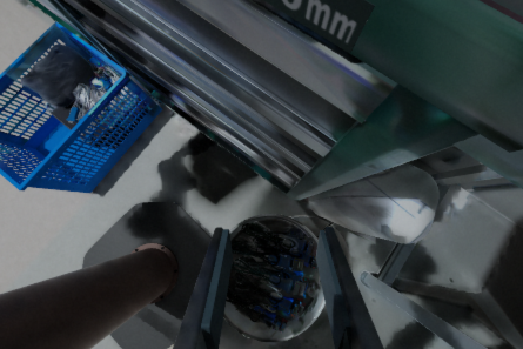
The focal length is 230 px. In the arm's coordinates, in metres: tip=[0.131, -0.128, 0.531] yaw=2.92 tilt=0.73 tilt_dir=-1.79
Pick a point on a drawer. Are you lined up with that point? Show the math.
Drawer: at (243, 92)
Spot straight below the gripper: (269, 217)
Offset right in the image: about -0.029 m
Offset up in the image: about 0.138 m
Image right, in the arm's axes = (cos(yaw), sin(yaw)) = (cos(2.92), sin(2.92)) = (-0.976, 0.220)
Image up, in the arm's axes = (-sin(yaw), cos(yaw)) = (-0.220, -0.976)
Move = offset right * image right + offset up * image up = -0.029 * (-0.976, 0.220) + 0.138 * (-0.220, -0.976) = (-0.002, -0.141) m
Goal = tip + move = (0.131, -0.128) + (-0.002, -0.141) = (0.129, -0.269) m
Length of the move = sqrt((-0.002)^2 + (-0.141)^2) = 0.141 m
Lined up (within 0.02 m)? 0.141 >= 0.02, so no
